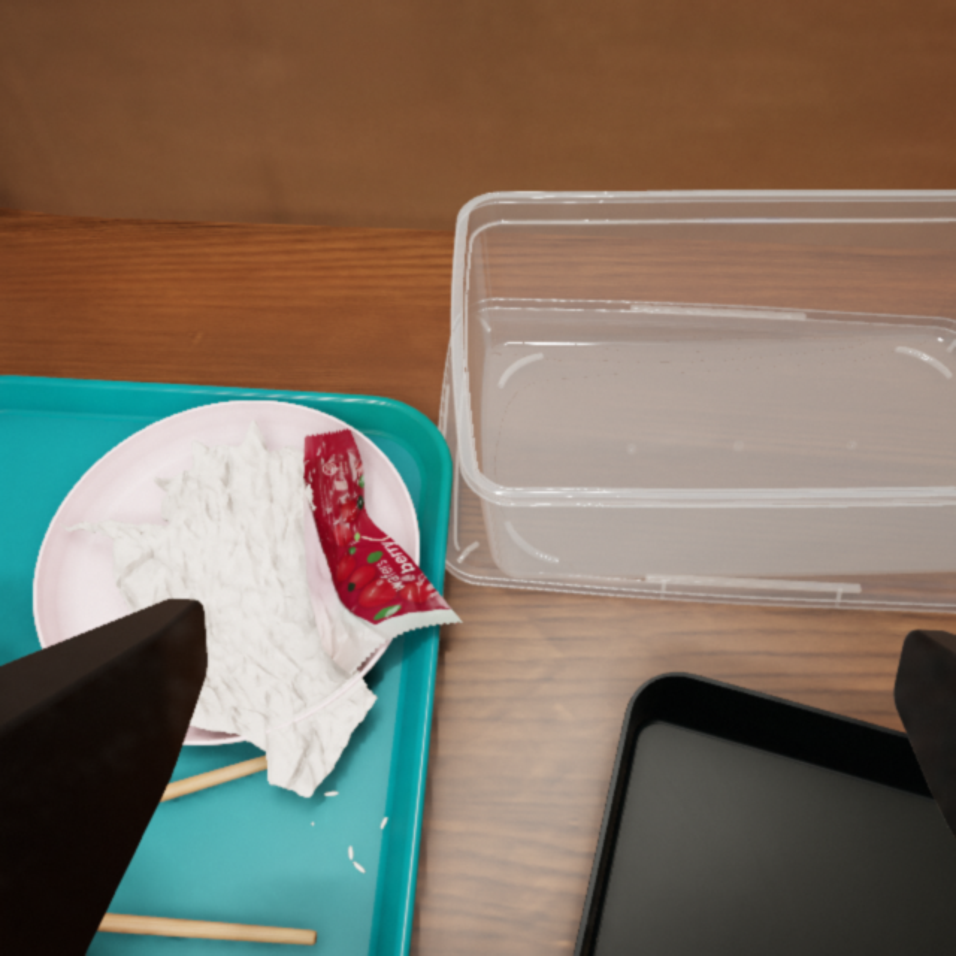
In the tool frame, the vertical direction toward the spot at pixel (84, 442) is down.
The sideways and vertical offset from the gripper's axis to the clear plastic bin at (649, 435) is 8.0 cm to the right and 7.6 cm down.
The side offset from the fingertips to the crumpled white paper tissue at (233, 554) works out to 13.1 cm to the left.
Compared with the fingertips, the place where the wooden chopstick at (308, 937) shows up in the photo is lower.
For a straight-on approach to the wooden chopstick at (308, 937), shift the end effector 8.1 cm to the left and 23.2 cm down.
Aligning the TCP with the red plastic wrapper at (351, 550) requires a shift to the left.
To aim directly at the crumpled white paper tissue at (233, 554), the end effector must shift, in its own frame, down.
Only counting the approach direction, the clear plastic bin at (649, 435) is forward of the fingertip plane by 37.8 cm.
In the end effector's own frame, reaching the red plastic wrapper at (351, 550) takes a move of 7.6 cm to the left, 11.5 cm down and 30.4 cm forward.
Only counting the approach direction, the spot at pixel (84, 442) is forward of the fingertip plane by 37.1 cm.
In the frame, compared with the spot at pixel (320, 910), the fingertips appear higher.
